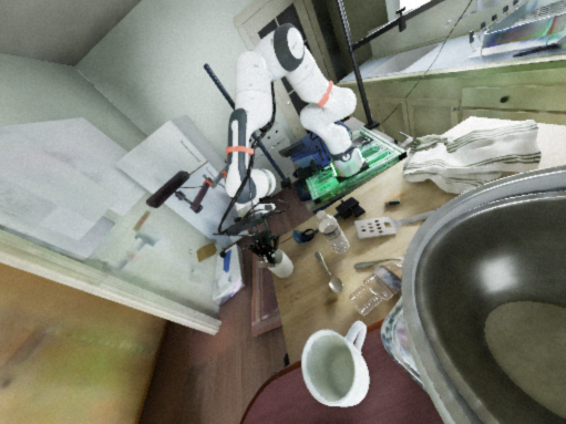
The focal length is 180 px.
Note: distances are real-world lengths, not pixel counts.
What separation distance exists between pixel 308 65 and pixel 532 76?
3.623 ft

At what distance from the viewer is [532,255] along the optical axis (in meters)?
0.20

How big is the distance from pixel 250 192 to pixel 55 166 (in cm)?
195.0

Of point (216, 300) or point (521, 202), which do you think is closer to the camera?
point (521, 202)

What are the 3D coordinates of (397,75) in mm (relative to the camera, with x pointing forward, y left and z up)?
(1458, -937, 1117)

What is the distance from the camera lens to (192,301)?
1782mm

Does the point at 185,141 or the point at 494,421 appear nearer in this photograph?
the point at 494,421

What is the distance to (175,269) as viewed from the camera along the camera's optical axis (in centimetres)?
182.7

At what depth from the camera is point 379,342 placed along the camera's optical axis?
31.6 cm

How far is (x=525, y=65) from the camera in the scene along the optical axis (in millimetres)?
799

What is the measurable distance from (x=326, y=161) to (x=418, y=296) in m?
1.10

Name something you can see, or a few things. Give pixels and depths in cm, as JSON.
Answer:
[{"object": "white cup", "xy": [332, 383], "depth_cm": 30.4}, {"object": "slotted metal spatula", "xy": [393, 223], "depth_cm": 61.8}, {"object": "silver metal bowl", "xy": [544, 184], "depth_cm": 16.4}, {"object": "kitchen drawer", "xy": [538, 95], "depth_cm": 83.4}, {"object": "clear plastic bottle", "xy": [378, 282], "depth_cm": 47.6}, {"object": "striped cloth towel", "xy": [494, 144], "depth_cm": 54.7}]

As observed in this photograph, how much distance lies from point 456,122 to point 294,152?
1.16 meters

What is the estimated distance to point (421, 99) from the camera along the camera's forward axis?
138.8cm

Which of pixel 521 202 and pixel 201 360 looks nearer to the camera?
pixel 521 202

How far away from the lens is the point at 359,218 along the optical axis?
0.71 meters

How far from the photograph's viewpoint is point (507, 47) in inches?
36.53

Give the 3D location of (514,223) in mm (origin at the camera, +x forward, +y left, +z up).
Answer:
(184, -239, -11)
